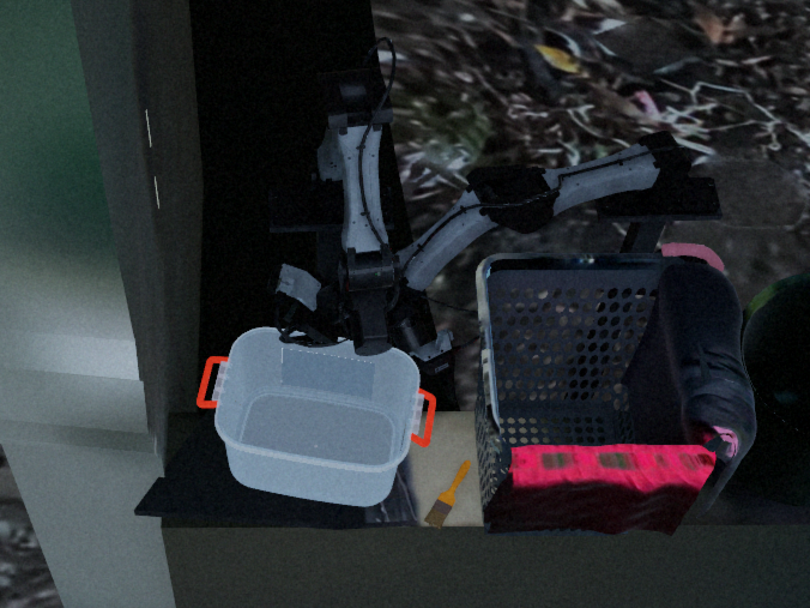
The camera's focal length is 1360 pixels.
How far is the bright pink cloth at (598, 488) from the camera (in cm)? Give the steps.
True size ≈ 29.0 cm
Endpoints: (498, 487), (699, 490)
Apparent size = √((699 - 498)² + (490 - 487)²) = 201 px
Distance from the camera = focal length × true size / apparent size = 1360 × 29.0 / 201 = 196.2 cm
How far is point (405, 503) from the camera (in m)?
2.242
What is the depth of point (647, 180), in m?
2.195
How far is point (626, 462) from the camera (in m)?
1.876
